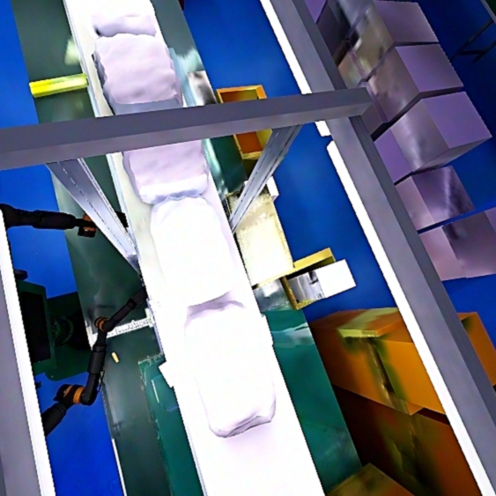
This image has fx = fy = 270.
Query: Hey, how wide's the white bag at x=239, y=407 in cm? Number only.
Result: 25.2
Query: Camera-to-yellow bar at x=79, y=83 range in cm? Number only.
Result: 160.7
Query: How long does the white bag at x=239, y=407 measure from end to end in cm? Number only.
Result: 42.2
